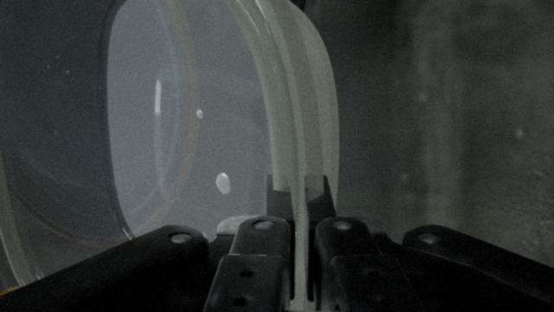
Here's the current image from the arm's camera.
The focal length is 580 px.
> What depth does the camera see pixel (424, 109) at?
0.395 meters.
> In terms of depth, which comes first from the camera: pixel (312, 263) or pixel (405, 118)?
Pixel (312, 263).
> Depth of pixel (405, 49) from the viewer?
0.381 meters.
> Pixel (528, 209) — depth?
0.384 meters.
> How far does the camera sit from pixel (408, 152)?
0.401 meters.
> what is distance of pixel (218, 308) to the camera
0.088 meters.
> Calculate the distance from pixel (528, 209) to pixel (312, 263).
0.292 meters.
